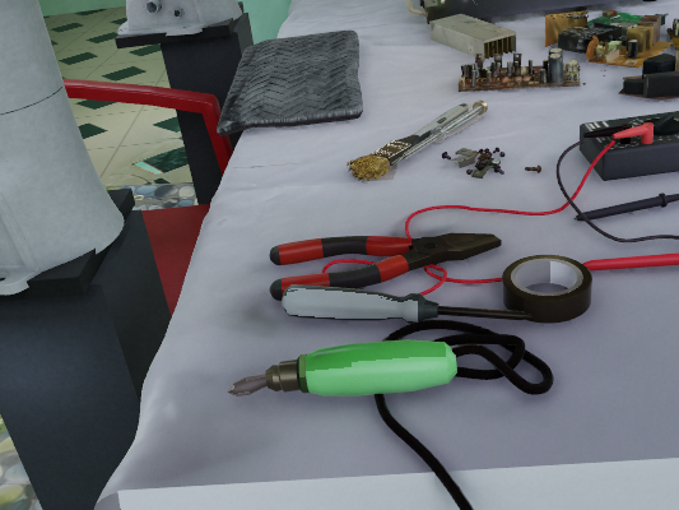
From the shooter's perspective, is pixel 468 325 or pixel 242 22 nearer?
pixel 468 325

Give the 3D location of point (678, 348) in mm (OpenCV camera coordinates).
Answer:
(218, 60, 517)

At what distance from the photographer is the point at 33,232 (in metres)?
0.67

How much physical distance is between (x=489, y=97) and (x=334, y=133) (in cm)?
19.4

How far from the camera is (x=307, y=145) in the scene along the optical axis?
890 millimetres

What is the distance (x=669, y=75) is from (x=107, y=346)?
0.65 metres

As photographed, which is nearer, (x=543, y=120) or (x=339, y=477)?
(x=339, y=477)

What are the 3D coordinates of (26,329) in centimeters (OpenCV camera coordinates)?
(-28.2, 6.7, 71.3)

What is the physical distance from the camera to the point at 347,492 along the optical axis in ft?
1.50

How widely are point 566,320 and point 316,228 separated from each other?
0.827 ft

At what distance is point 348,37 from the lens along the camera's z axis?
1.18 meters

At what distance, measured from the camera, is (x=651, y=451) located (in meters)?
0.44

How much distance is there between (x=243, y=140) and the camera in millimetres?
928

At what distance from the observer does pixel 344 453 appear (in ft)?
1.55

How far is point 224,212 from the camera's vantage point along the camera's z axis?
771 millimetres

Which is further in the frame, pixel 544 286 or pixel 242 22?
pixel 242 22

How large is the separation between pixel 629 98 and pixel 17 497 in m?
1.22
